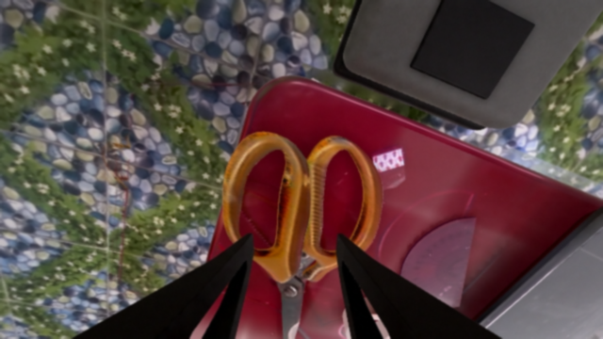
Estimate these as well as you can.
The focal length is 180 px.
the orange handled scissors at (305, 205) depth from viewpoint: 12 cm
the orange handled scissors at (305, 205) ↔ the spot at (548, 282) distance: 24 cm
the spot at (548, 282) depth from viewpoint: 16 cm
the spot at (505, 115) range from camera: 43 cm
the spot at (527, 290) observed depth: 15 cm
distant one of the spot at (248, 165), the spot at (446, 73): The spot at (446, 73)
